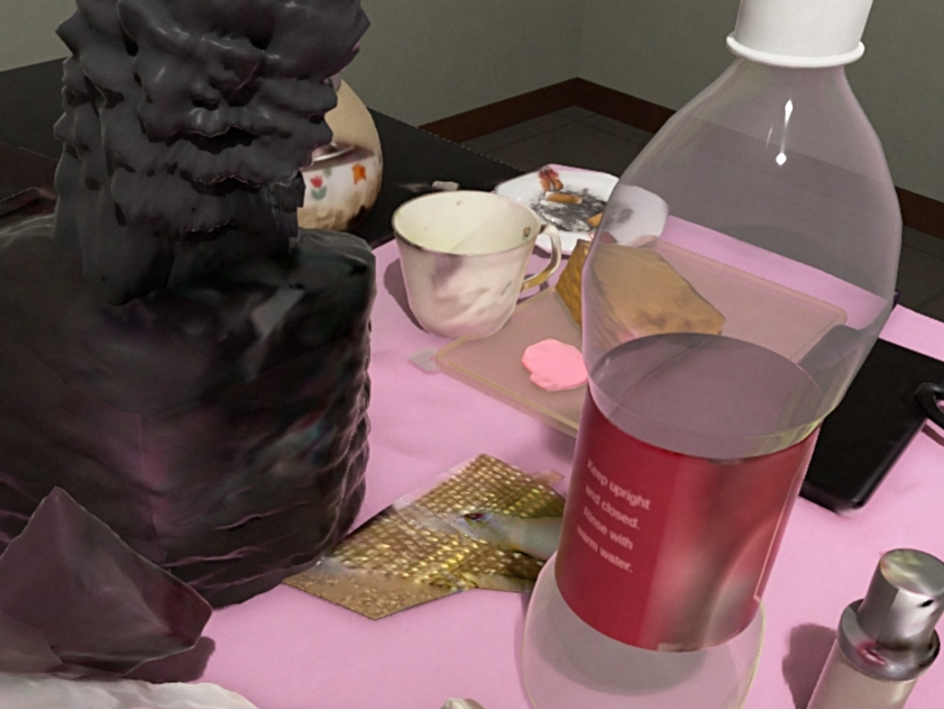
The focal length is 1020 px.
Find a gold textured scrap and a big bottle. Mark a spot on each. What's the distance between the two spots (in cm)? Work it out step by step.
Gold textured scrap: at (405, 556), depth ~ 48.0 cm
Big bottle: at (678, 488), depth ~ 31.6 cm
Offset across the image ~ 9.1 cm
Depth offset = 48.0 - 31.6 = 16.4 cm
Total distance = sqrt(offset across the image**2 + depth offset**2) = sqrt(9.1**2 + 16.4**2) = 18.8 cm
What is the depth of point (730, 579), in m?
0.340
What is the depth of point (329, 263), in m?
0.386
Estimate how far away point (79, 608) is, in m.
0.352
